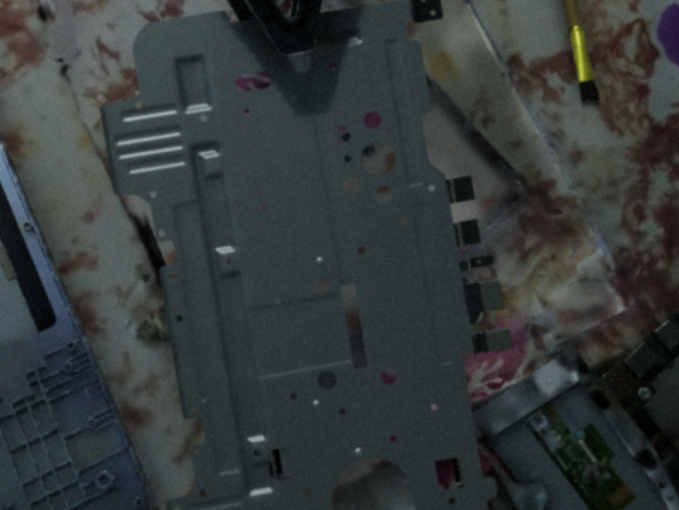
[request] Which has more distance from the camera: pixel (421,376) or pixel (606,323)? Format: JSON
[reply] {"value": "pixel (606,323)"}
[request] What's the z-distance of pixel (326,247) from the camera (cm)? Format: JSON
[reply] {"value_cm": 42}
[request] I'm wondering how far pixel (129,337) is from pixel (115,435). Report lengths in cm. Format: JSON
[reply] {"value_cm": 6}
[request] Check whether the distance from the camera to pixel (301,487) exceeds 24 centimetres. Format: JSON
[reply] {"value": true}
